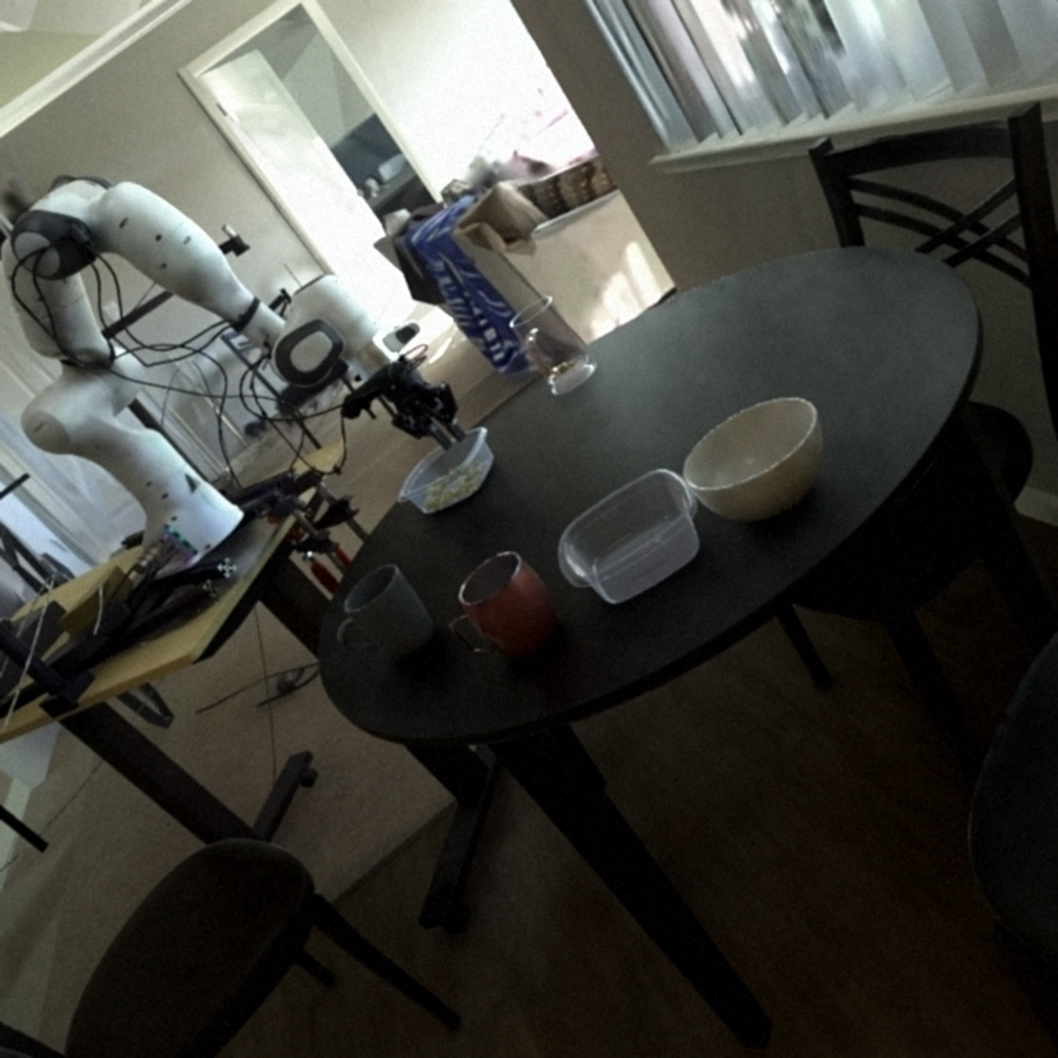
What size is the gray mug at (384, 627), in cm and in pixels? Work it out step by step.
Real size: about 12.1 cm
Edge pixels: (355, 586), (406, 658)
Size in pixels = sqrt((406 - 355)^2 + (658 - 586)^2) = 88 px
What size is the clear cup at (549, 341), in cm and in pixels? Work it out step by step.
Real size: about 17.3 cm
Edge pixels: (527, 307), (578, 384)
Size in pixels = sqrt((578 - 527)^2 + (384 - 307)^2) = 92 px
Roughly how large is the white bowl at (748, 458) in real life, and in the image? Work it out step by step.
Real size: about 14.8 cm
Edge pixels: (701, 501), (819, 423)
Size in pixels = sqrt((819 - 701)^2 + (501 - 423)^2) = 141 px
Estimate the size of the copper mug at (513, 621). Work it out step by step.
Real size: about 12.6 cm
Edge pixels: (468, 576), (542, 650)
Size in pixels = sqrt((542 - 468)^2 + (650 - 576)^2) = 105 px
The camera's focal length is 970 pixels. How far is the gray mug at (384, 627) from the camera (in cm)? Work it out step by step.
Depth = focal length * real size / size in pixels = 970 * 12.1 / 88 = 133.4 cm
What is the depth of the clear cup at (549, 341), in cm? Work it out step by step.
Depth = focal length * real size / size in pixels = 970 * 17.3 / 92 = 182.4 cm
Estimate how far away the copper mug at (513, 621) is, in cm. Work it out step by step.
Depth = focal length * real size / size in pixels = 970 * 12.6 / 105 = 116.4 cm
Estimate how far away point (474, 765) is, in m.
2.128
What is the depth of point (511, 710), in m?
1.069
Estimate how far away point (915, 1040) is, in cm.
129.6
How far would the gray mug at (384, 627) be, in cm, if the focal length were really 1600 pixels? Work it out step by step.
Depth = focal length * real size / size in pixels = 1600 * 12.1 / 88 = 220.0 cm
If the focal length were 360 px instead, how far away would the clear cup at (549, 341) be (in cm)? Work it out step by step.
Depth = focal length * real size / size in pixels = 360 * 17.3 / 92 = 67.7 cm
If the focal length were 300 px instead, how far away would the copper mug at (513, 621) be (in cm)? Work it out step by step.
Depth = focal length * real size / size in pixels = 300 * 12.6 / 105 = 36.0 cm
